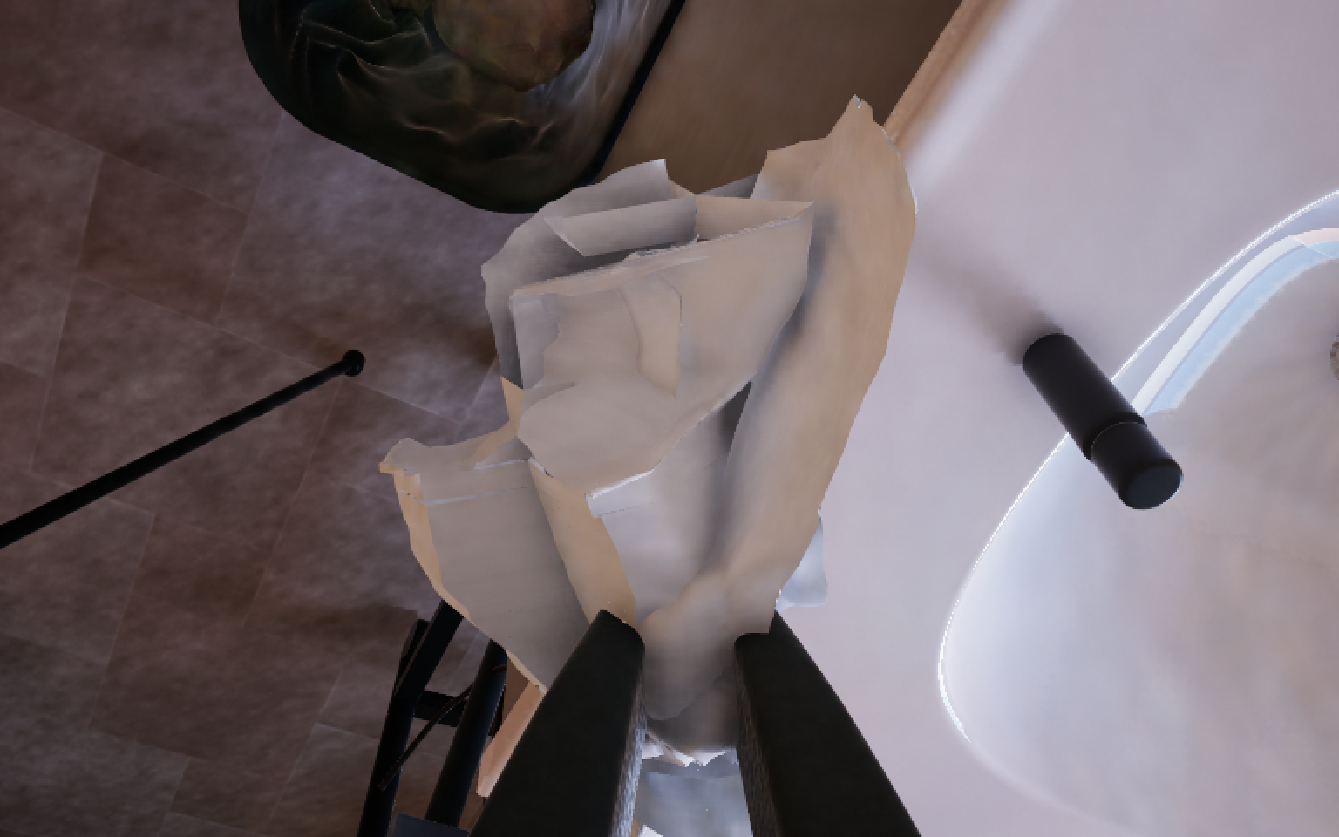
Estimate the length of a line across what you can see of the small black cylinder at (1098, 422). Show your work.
Actual size ≈ 1.7 cm
Opposite edges: (1074, 442), (1128, 400)
Apparent size = √((1128 − 1074)² + (442 − 400)²) = 68 px
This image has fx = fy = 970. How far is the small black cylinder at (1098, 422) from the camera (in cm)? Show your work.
Distance = focal length × actual size ÷ apparent size = 970 × 1.7 ÷ 68 = 24.2 cm
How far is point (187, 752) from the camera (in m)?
1.502
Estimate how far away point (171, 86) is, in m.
0.971
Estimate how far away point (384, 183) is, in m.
1.035
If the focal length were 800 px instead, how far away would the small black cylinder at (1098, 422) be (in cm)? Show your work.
Distance = focal length × actual size ÷ apparent size = 800 × 1.7 ÷ 68 = 20.0 cm
